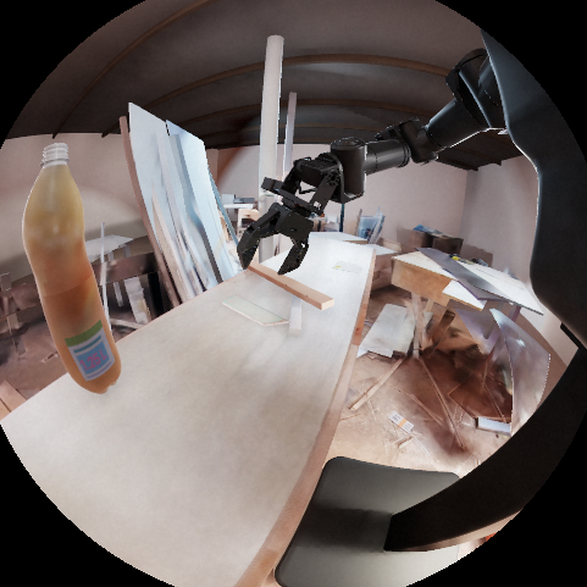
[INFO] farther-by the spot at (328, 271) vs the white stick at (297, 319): 33.1 cm.
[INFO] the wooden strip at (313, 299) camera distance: 45.9 cm.
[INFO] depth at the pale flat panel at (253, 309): 46.3 cm.
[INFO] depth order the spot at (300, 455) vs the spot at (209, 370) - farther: The spot at (209, 370).
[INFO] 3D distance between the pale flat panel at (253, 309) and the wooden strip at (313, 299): 12.8 cm.
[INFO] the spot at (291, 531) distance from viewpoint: 11.6 cm.
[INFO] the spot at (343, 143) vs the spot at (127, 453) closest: The spot at (127, 453).
